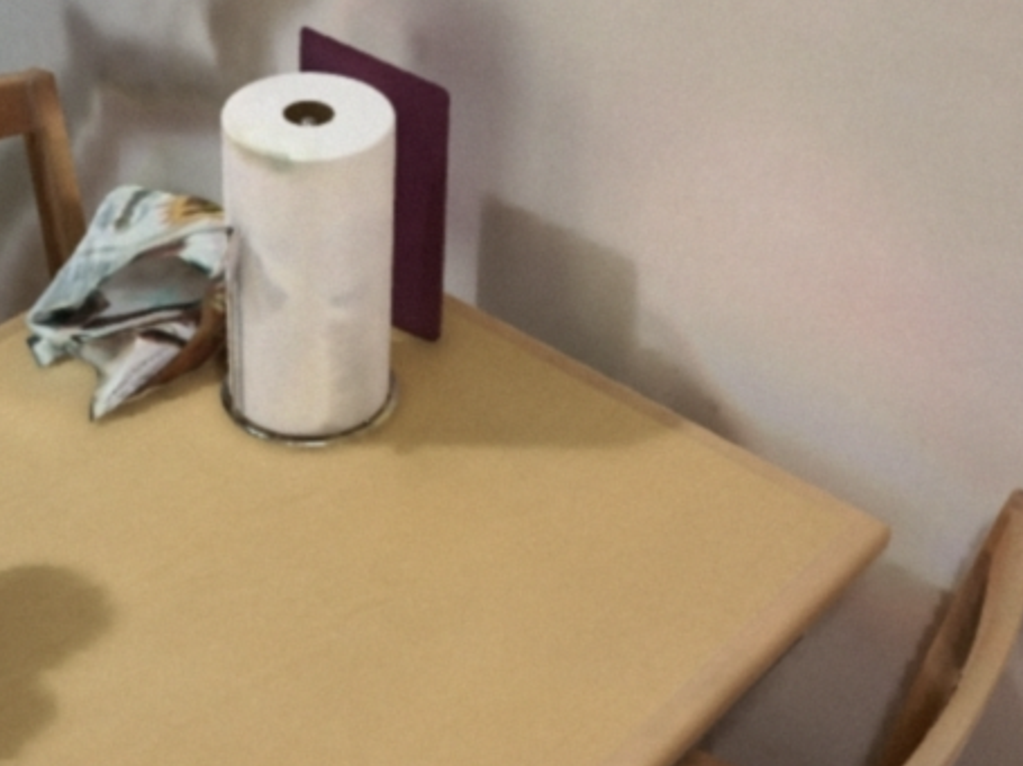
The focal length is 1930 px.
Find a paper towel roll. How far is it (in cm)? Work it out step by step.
Pixel: (318, 317)
Opposite edges: (300, 435), (309, 72)
Span in pixels = √((309 − 300)² + (435 − 72)²) = 363 px
Physical span ≈ 31.2 cm
Distance from the camera = focal length × physical span ÷ span in pixels = 1930 × 31.2 ÷ 363 = 165.9 cm
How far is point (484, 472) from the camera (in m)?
1.65
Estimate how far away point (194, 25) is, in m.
2.07
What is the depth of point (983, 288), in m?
1.54
